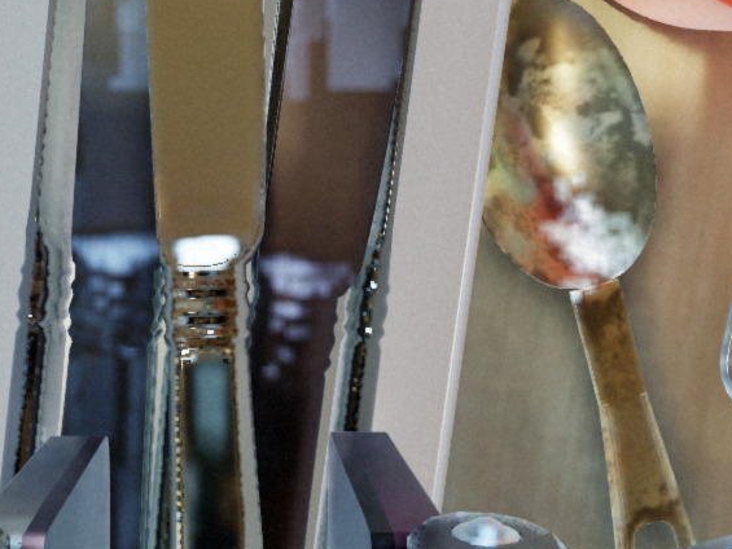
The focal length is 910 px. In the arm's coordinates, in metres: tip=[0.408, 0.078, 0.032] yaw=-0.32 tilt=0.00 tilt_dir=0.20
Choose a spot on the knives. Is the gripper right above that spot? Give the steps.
Knives: pixel (196, 237)
Going straight down, the gripper lands at: (224, 443)
Offset right in the picture ≈ -0.005 m
Offset up in the picture ≈ 0.034 m
Picture right, in the arm's axes = (cos(yaw), sin(yaw)) = (cos(-0.32), sin(-0.32)) = (0.949, -0.315)
Picture up, in the arm's axes = (-sin(yaw), cos(yaw)) = (0.315, 0.949)
Move = offset right × picture right + offset up × picture up = -0.005 × (0.949, -0.315) + 0.034 × (0.315, 0.949) = (0.006, 0.034) m
Target = tip + move = (0.408, 0.078) + (0.006, 0.034) = (0.414, 0.112) m
Length of the move = √(0.006² + 0.034²) = 0.035 m
Lined up (within 0.02 m)? 0.035 ≥ 0.02, so no
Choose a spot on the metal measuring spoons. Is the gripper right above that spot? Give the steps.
Metal measuring spoons: pixel (577, 117)
Going straight down, the gripper lands at: (224, 443)
Offset right in the picture ≈ 0.066 m
Offset up in the picture ≈ 0.056 m
Picture right, in the arm's axes = (cos(yaw), sin(yaw)) = (cos(-0.32), sin(-0.32)) = (0.949, -0.315)
Picture up, in the arm's axes = (-sin(yaw), cos(yaw)) = (0.315, 0.949)
Move = offset right × picture right + offset up × picture up = 0.066 × (0.949, -0.315) + 0.056 × (0.315, 0.949) = (0.080, 0.032) m
Target = tip + move = (0.408, 0.078) + (0.080, 0.032) = (0.488, 0.110) m
Length of the move = √(0.080² + 0.032²) = 0.086 m
Lined up (within 0.02 m)? 0.086 ≥ 0.02, so no
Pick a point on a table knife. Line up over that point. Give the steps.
Table knife: pixel (368, 319)
Going straight down, the gripper lands at: (224, 443)
Offset right in the picture ≈ 0.025 m
Offset up in the picture ≈ 0.020 m
Picture right, in the arm's axes = (cos(yaw), sin(yaw)) = (cos(-0.32), sin(-0.32)) = (0.949, -0.315)
Picture up, in the arm's axes = (-sin(yaw), cos(yaw)) = (0.315, 0.949)
Move = offset right × picture right + offset up × picture up = 0.025 × (0.949, -0.315) + 0.020 × (0.315, 0.949) = (0.030, 0.011) m
Target = tip + move = (0.408, 0.078) + (0.030, 0.011) = (0.438, 0.089) m
Length of the move = √(0.030² + 0.011²) = 0.032 m
Lined up to begin with (within 0.02 m)? 0.032 ≥ 0.02, so no
